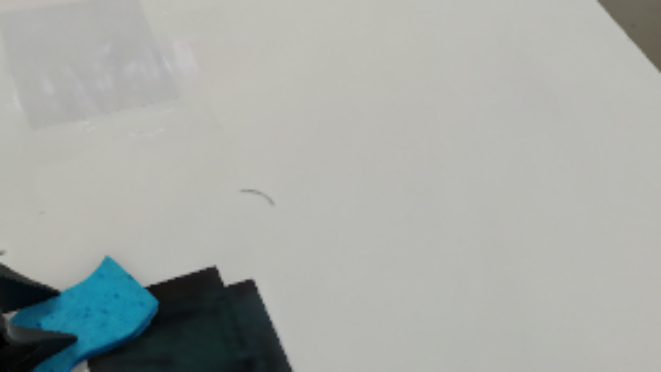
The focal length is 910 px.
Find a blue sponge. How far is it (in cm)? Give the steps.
Position in the image: (100, 324)
Edges: (61, 291), (103, 352)
Apparent size = √((103 - 61)² + (352 - 291)²) = 74 px
Actual size ≈ 6.4 cm
Distance from the camera = focal length × actual size / apparent size = 910 × 6.4 / 74 = 78.7 cm
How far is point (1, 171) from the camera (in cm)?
85.9
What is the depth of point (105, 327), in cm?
74.7
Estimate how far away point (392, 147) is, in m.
0.940
